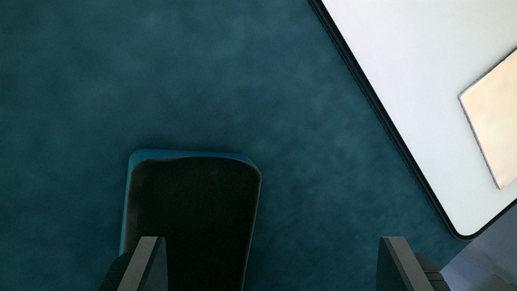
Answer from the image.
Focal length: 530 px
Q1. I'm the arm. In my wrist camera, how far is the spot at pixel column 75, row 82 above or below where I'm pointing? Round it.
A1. up 5 cm

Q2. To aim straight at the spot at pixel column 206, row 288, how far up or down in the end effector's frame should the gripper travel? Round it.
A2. down 4 cm

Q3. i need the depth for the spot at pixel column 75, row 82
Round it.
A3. approx. 20 cm

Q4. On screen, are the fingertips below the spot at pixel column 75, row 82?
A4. yes

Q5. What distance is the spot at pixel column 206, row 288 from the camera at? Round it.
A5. approx. 22 cm

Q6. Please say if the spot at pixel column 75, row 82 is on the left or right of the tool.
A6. left

